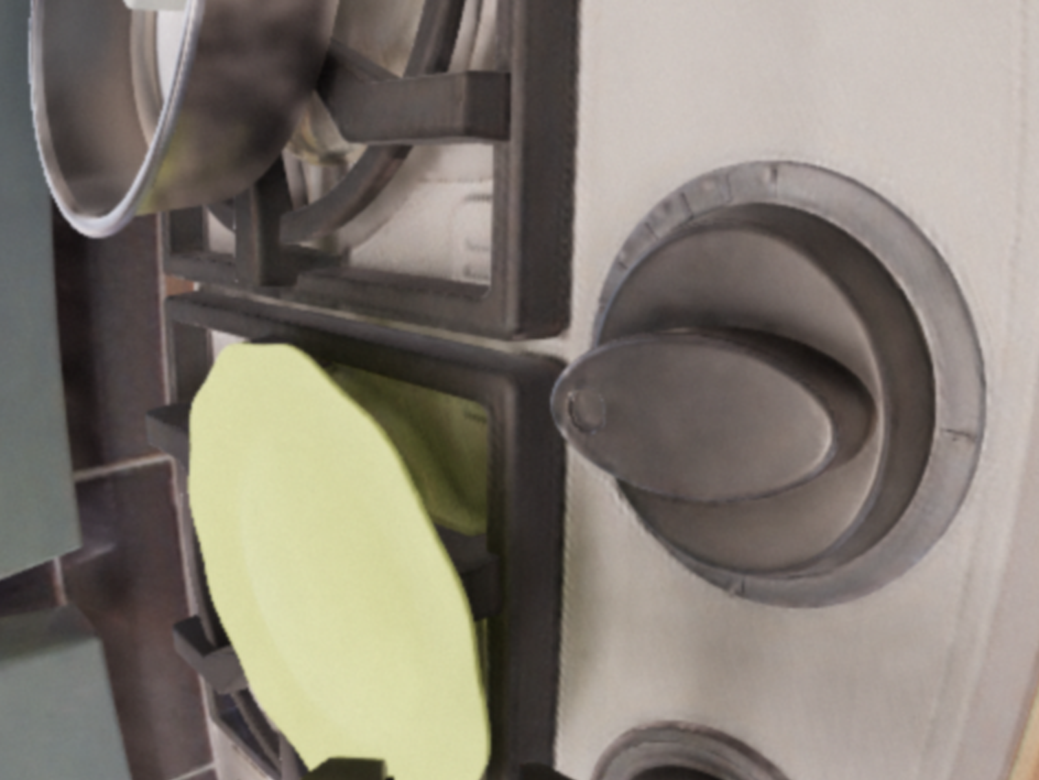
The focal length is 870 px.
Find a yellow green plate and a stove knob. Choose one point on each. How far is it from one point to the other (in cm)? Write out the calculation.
Yellow green plate: at (280, 443), depth ≈ 15.5 cm
Stove knob: at (784, 373), depth ≈ 8.5 cm
Gap across the image ≈ 7.1 cm
Depth gap = 15.5 - 8.5 = 7.0 cm
Distance = sqrt(gap across the image^2 + depth gap^2) = sqrt(7.1^2 + 7.0^2) = 10.0 cm
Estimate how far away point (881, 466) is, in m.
0.089
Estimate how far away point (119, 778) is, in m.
0.253
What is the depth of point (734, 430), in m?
0.091
